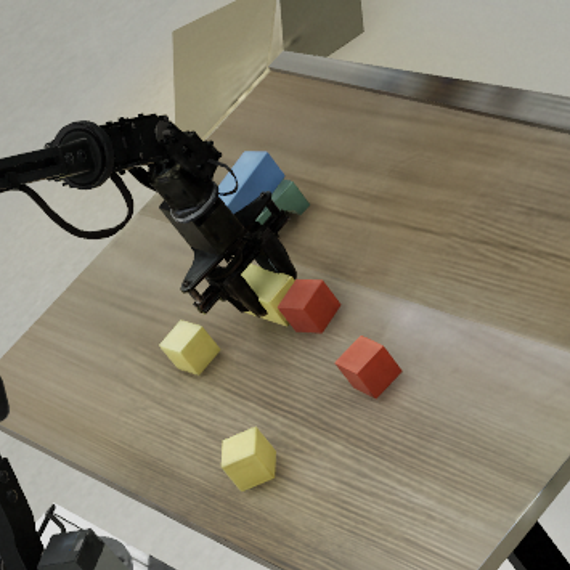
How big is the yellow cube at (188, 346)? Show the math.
True span ≈ 4.1 cm
Endpoints: (171, 329), (208, 366)
Span in pixels = √((208 − 171)² + (366 − 329)²) = 52 px
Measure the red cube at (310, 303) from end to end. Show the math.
True span ≈ 4.3 cm
Endpoints: (293, 328), (325, 282)
Span in pixels = √((325 − 293)² + (328 − 282)²) = 56 px
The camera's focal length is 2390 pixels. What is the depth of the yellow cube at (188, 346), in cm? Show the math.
Depth = focal length × true span / span in pixels = 2390 × 4.1 / 52 = 188.4 cm
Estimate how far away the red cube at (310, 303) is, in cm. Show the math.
Depth = focal length × true span / span in pixels = 2390 × 4.3 / 56 = 183.5 cm
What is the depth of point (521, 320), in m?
1.655
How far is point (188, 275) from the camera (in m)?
1.795
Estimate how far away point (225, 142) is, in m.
2.060
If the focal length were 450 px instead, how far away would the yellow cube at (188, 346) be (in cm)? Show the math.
Depth = focal length × true span / span in pixels = 450 × 4.1 / 52 = 35.5 cm
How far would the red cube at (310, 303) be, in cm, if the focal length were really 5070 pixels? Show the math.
Depth = focal length × true span / span in pixels = 5070 × 4.3 / 56 = 389.3 cm
